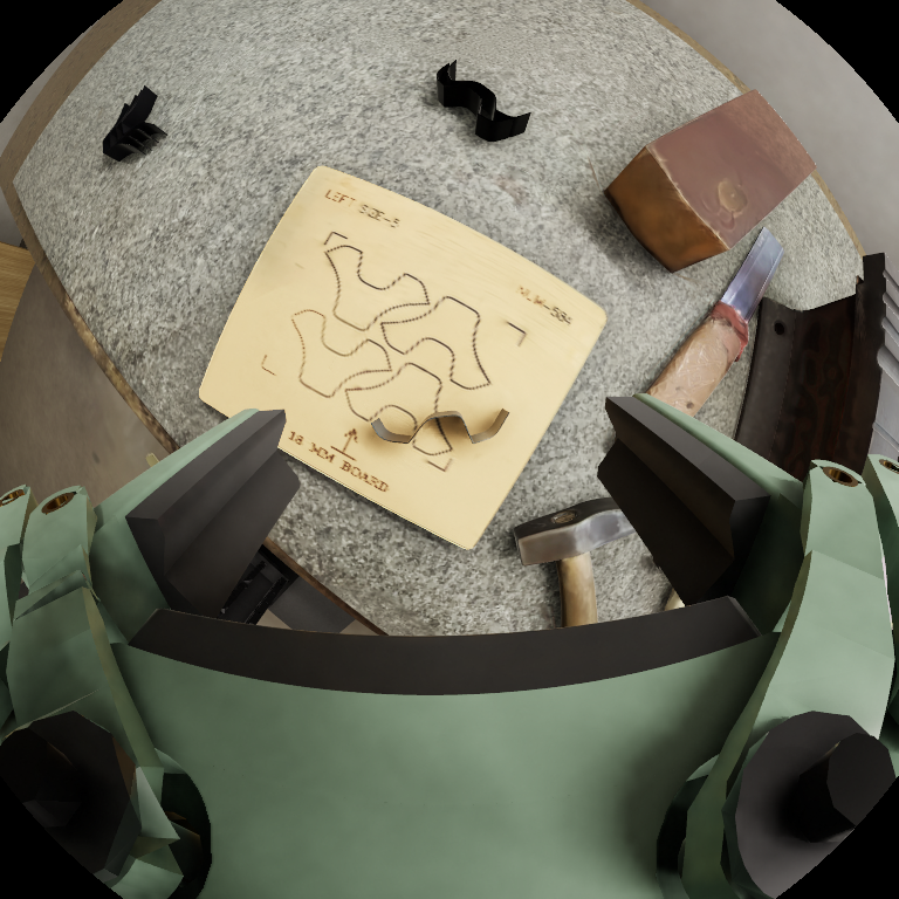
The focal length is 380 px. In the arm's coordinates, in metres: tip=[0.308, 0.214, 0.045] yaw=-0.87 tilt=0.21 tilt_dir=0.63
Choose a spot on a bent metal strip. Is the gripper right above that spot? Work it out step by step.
Bent metal strip: pixel (502, 418)
Going straight down, the gripper lands at: (446, 398)
Error right in the image ≈ 0.028 m
Error up in the image ≈ -0.010 m
Image right, in the arm's axes = (cos(yaw), sin(yaw)) = (cos(-0.87), sin(-0.87)) = (0.645, -0.764)
Image up, in the arm's axes = (-sin(yaw), cos(yaw)) = (0.764, 0.645)
Move = error right · image right + error up · image up = 0.028 · (0.645, -0.764) + (-0.010) · (0.764, 0.645) = (0.010, -0.028) m
New position = tip + move = (0.308, 0.214) + (0.010, -0.028) = (0.318, 0.186) m
Length of the move = √(0.010² + (-0.028)²) = 0.030 m
Lined up (within 0.02 m)? 0.030 ≥ 0.02, so no
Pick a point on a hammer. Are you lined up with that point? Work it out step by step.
Hammer: pixel (578, 535)
Going straight down, the gripper lands at: (446, 398)
Error right in the image ≈ 0.077 m
Error up in the image ≈ -0.082 m
Image right, in the arm's axes = (cos(yaw), sin(yaw)) = (cos(-0.87), sin(-0.87)) = (0.645, -0.764)
Image up, in the arm's axes = (-sin(yaw), cos(yaw)) = (0.764, 0.645)
Move = error right · image right + error up · image up = 0.077 · (0.645, -0.764) + (-0.082) · (0.764, 0.645) = (-0.013, -0.112) m
New position = tip + move = (0.308, 0.214) + (-0.013, -0.112) = (0.295, 0.102) m
Length of the move = √((-0.013)² + (-0.112)²) = 0.113 m
Lined up (within 0.02 m)? 0.113 ≥ 0.02, so no
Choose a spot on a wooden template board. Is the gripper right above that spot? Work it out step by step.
Wooden template board: pixel (404, 296)
Going straight down, the gripper lands at: (446, 398)
Error right in the image ≈ -0.021 m
Error up in the image ≈ 0.059 m
Image right, in the arm's axes = (cos(yaw), sin(yaw)) = (cos(-0.87), sin(-0.87)) = (0.645, -0.764)
Image up, in the arm's axes = (-sin(yaw), cos(yaw)) = (0.764, 0.645)
Move = error right · image right + error up · image up = -0.021 · (0.645, -0.764) + 0.059 · (0.764, 0.645) = (0.032, 0.054) m
New position = tip + move = (0.308, 0.214) + (0.032, 0.054) = (0.340, 0.268) m
Length of the move = √(0.032² + 0.054²) = 0.063 m
Lined up (within 0.02 m)? 0.063 ≥ 0.02, so no
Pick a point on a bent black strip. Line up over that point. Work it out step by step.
Bent black strip: pixel (446, 94)
Going straight down, the gripper lands at: (446, 398)
Error right in the image ≈ 0.008 m
Error up in the image ≈ 0.206 m
Image right, in the arm's axes = (cos(yaw), sin(yaw)) = (cos(-0.87), sin(-0.87)) = (0.645, -0.764)
Image up, in the arm's axes = (-sin(yaw), cos(yaw)) = (0.764, 0.645)
Move = error right · image right + error up · image up = 0.008 · (0.645, -0.764) + 0.206 · (0.764, 0.645) = (0.163, 0.127) m
New position = tip + move = (0.308, 0.214) + (0.163, 0.127) = (0.471, 0.341) m
Length of the move = √(0.163² + 0.127²) = 0.207 m
Lined up before the move (within 0.02 m)? 0.207 ≥ 0.02, so no
